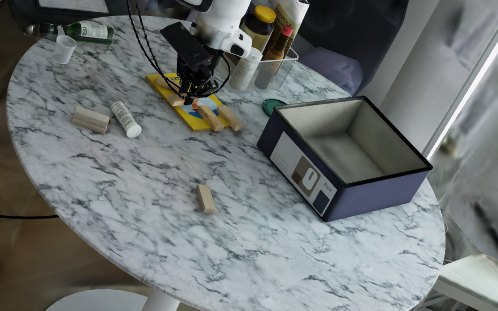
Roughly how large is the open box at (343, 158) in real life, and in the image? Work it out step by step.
Real size: about 32.7 cm
Opposite edges: (292, 104), (390, 206)
Apparent size = sqrt((390 - 292)^2 + (206 - 104)^2) = 141 px
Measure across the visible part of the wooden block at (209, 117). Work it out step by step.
Real size: about 7.7 cm
Opposite edges: (200, 106), (221, 130)
Apparent size = sqrt((221 - 200)^2 + (130 - 106)^2) = 32 px
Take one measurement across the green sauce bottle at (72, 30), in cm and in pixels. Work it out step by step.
Real size: about 15.8 cm
Opposite edges: (48, 28), (114, 36)
Apparent size = sqrt((114 - 48)^2 + (36 - 28)^2) = 66 px
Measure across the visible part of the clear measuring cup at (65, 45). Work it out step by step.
Real size: about 4.4 cm
Opposite edges: (55, 44), (74, 47)
Apparent size = sqrt((74 - 55)^2 + (47 - 44)^2) = 19 px
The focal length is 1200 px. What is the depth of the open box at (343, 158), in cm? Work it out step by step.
Depth = focal length * real size / apparent size = 1200 * 32.7 / 141 = 278.3 cm
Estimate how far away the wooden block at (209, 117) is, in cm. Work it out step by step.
Depth = focal length * real size / apparent size = 1200 * 7.7 / 32 = 288.8 cm
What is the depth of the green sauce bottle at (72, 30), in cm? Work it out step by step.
Depth = focal length * real size / apparent size = 1200 * 15.8 / 66 = 287.3 cm
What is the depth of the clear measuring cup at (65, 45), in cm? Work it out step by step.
Depth = focal length * real size / apparent size = 1200 * 4.4 / 19 = 277.9 cm
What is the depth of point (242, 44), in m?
2.618
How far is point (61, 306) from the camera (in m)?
3.166
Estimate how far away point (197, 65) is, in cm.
255.3
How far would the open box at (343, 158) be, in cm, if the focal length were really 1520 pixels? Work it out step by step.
Depth = focal length * real size / apparent size = 1520 * 32.7 / 141 = 352.5 cm
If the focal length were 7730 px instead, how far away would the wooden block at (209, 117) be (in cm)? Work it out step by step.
Depth = focal length * real size / apparent size = 7730 * 7.7 / 32 = 1860.0 cm
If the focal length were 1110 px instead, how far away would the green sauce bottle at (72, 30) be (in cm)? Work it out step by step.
Depth = focal length * real size / apparent size = 1110 * 15.8 / 66 = 265.7 cm
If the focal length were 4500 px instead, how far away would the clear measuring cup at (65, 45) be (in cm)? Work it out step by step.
Depth = focal length * real size / apparent size = 4500 * 4.4 / 19 = 1042.1 cm
